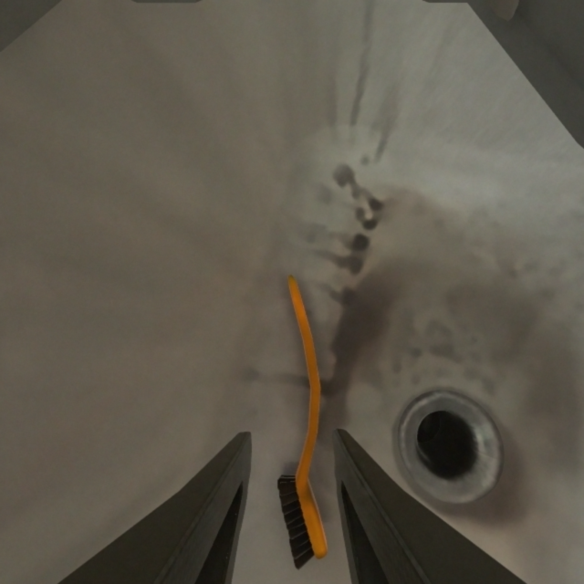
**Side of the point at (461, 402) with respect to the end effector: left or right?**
right

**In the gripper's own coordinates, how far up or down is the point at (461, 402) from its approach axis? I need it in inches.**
0.7 down

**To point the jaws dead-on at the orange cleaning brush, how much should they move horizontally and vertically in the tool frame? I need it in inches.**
0.2 to the right, 2.2 down

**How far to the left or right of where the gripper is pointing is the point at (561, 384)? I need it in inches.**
6.2 to the right

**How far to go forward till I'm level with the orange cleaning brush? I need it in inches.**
0.8

